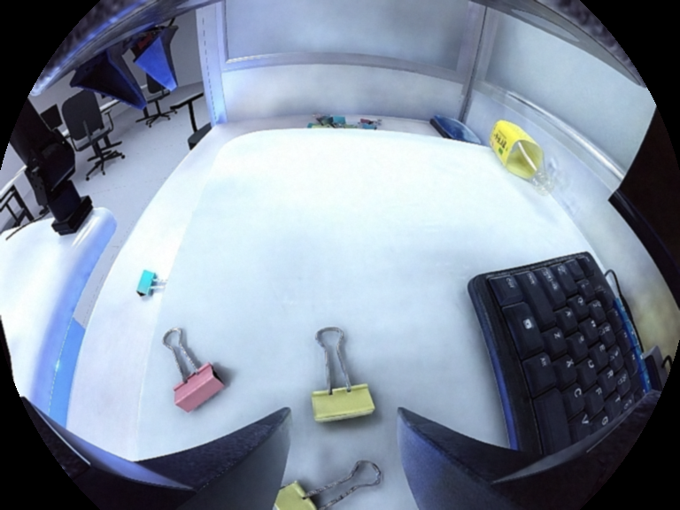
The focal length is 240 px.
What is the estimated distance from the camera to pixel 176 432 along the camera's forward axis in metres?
0.077

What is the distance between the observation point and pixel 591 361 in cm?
7.6

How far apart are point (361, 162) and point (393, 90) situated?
36.2 cm

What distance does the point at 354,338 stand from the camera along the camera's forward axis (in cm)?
12.1

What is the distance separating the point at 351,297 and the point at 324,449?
0.083 metres

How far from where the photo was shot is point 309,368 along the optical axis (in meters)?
0.109

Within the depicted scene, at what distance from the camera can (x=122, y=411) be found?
111 millimetres

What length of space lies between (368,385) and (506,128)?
1.241 ft

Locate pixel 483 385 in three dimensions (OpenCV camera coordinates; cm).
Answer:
(7.9, 7.1, 10.2)

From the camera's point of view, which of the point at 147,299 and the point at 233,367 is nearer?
the point at 233,367

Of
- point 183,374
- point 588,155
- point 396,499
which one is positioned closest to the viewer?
point 396,499

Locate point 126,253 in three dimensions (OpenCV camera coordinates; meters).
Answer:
(-0.263, -0.002, 0.215)

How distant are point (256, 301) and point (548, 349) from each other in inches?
6.73

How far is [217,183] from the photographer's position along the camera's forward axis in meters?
0.209

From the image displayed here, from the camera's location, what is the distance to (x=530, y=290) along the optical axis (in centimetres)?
11.4

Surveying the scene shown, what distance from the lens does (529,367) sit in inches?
3.42
